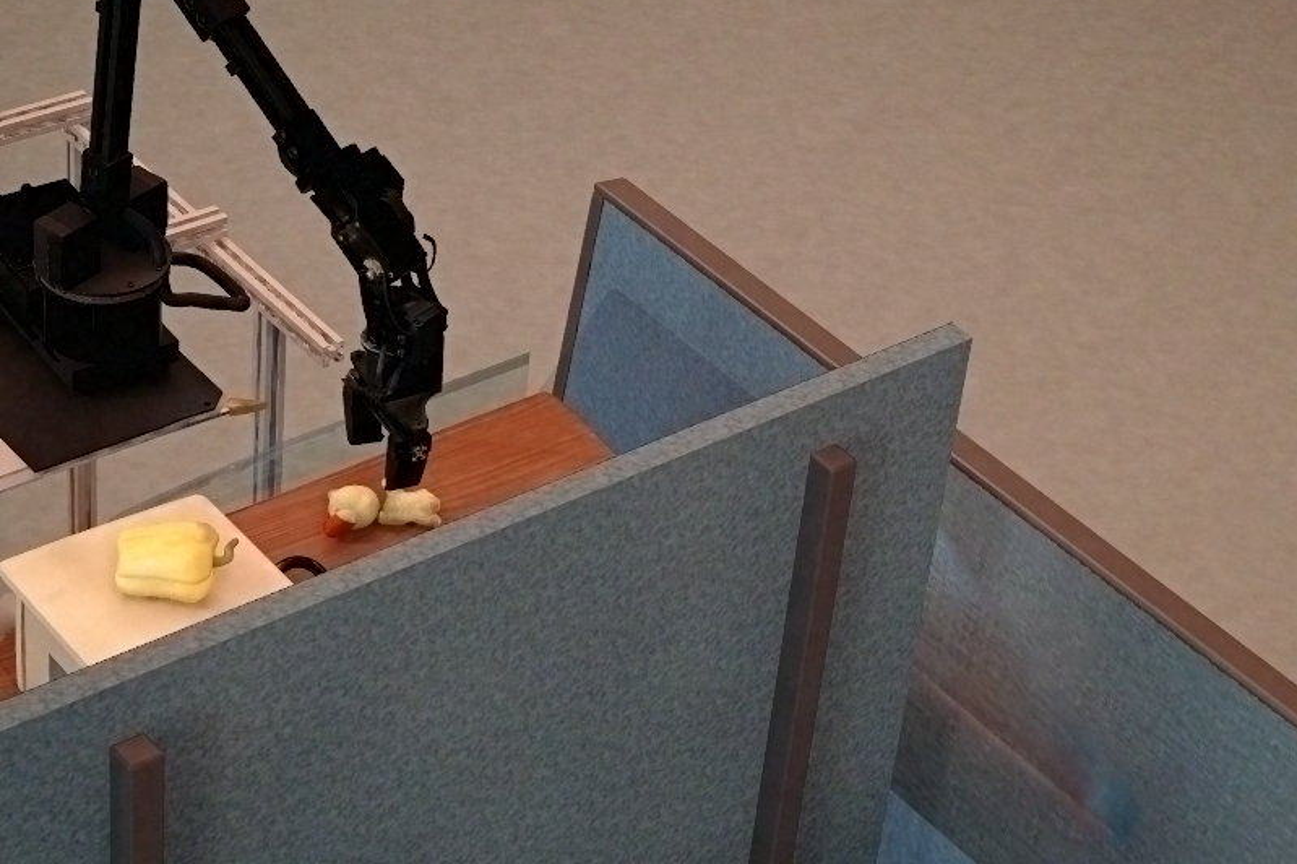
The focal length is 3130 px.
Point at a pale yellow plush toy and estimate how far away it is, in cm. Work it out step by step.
Position in the image: (357, 505)
Opposite edges: (329, 512), (439, 502)
Size in the image = sqrt((439 - 329)**2 + (512 - 502)**2) = 110 px
Actual size ~ 7.8 cm
Distance from the camera = focal length * actual size / size in the image = 3130 * 7.8 / 110 = 221.9 cm
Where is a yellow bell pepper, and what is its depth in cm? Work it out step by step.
Position in the image: (177, 567)
Opposite edges: (118, 558), (228, 563)
Size in the image = sqrt((228 - 118)**2 + (563 - 558)**2) = 110 px
Actual size ~ 6.8 cm
Distance from the camera = focal length * actual size / size in the image = 3130 * 6.8 / 110 = 193.5 cm
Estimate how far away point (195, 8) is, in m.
2.076
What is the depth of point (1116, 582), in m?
2.161
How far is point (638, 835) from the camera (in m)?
2.025
